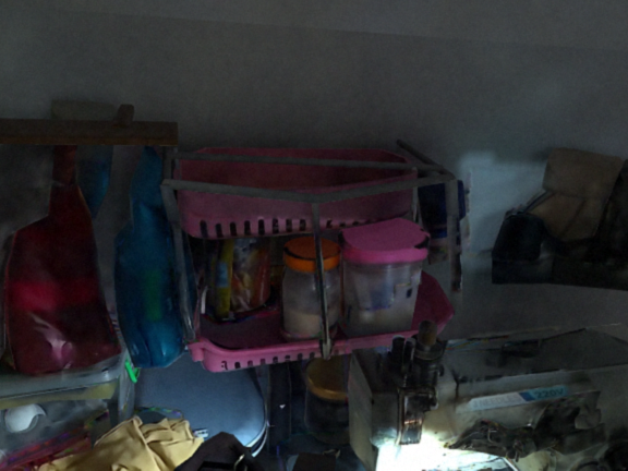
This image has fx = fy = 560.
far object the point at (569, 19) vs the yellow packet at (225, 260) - The point at (569, 19).
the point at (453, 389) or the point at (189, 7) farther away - The point at (189, 7).
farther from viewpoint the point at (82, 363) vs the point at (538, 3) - The point at (538, 3).
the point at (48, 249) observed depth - 75 cm.
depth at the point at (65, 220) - 74 cm.
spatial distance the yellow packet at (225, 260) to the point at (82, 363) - 24 cm.
